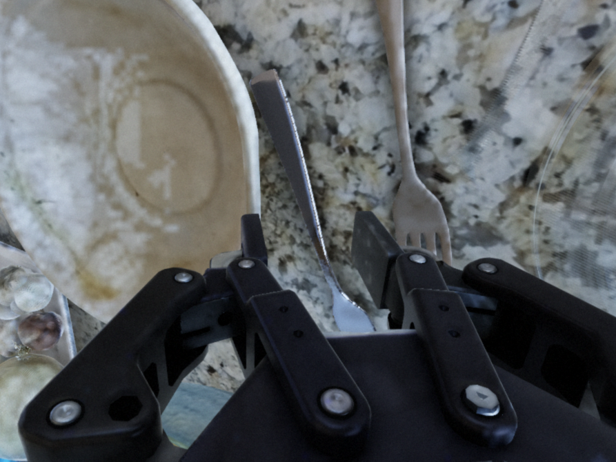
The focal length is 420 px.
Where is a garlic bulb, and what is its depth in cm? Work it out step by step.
Position in the image: (10, 281)
Edges: (5, 266), (19, 315)
Apparent size = √((19 - 5)² + (315 - 266)²) = 51 px
Actual size ≈ 4.3 cm
Depth = focal length × actual size / apparent size = 420 × 4.3 / 51 = 35.4 cm
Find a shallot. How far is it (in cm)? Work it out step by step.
Position in the image: (43, 329)
Edges: (38, 313), (44, 350)
Apparent size = √((44 - 38)² + (350 - 313)²) = 37 px
Actual size ≈ 3.4 cm
Depth = focal length × actual size / apparent size = 420 × 3.4 / 37 = 38.6 cm
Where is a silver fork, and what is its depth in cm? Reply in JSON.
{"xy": [408, 203], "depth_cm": 20.5}
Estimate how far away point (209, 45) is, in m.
0.166
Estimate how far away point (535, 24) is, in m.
0.161
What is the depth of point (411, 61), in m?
0.186
